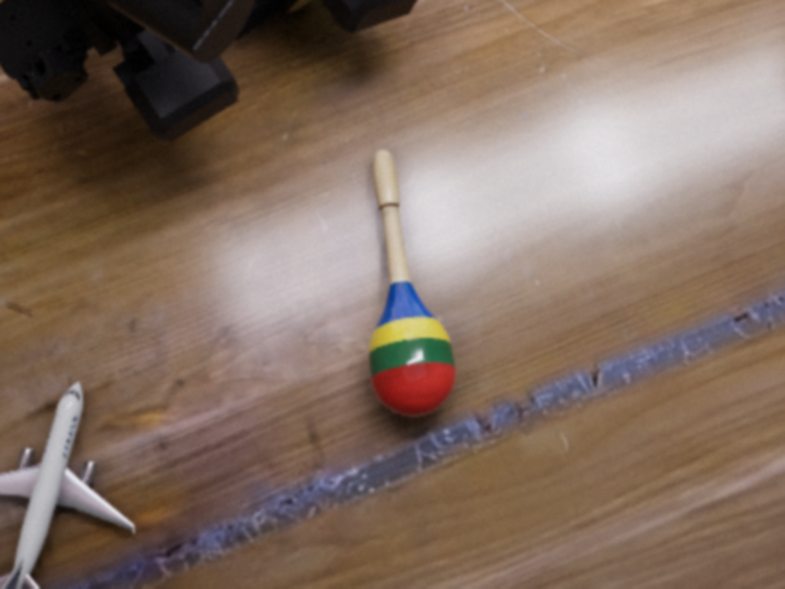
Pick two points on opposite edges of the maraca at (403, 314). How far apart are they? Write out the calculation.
True size ≈ 19.2 cm
Edges: (376, 151), (420, 415)
Size in pixels = √((420 − 376)² + (415 − 151)²) = 268 px
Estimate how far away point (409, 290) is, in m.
0.743
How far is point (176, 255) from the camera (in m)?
0.774
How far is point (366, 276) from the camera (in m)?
0.775
